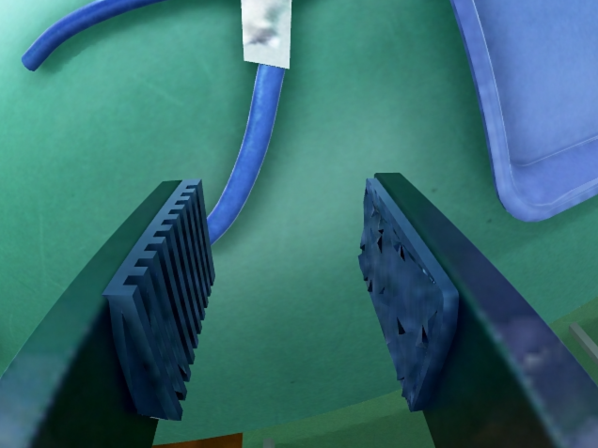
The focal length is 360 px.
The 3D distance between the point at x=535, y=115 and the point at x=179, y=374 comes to 16 centimeters.
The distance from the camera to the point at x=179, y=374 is 5 centimeters.
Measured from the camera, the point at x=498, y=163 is 11 centimeters away.
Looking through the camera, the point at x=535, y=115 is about 13 centimeters away.
